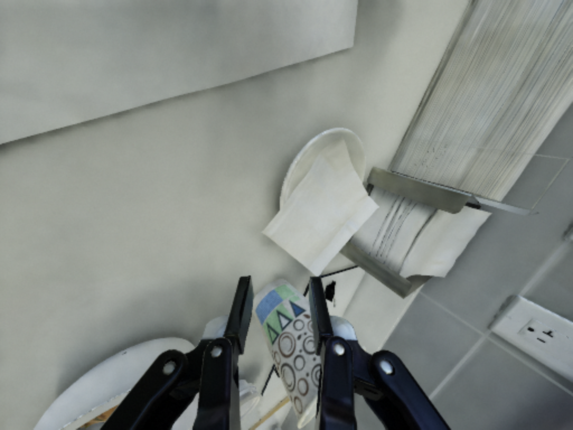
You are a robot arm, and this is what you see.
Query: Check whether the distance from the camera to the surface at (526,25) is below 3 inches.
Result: no
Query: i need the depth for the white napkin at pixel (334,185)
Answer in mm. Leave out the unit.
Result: 212
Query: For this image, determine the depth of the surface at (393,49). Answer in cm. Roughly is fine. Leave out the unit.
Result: 19
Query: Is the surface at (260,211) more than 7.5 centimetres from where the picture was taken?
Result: yes
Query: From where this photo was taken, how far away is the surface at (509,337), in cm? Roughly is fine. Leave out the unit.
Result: 28
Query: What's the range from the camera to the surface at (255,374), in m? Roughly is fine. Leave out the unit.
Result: 0.34
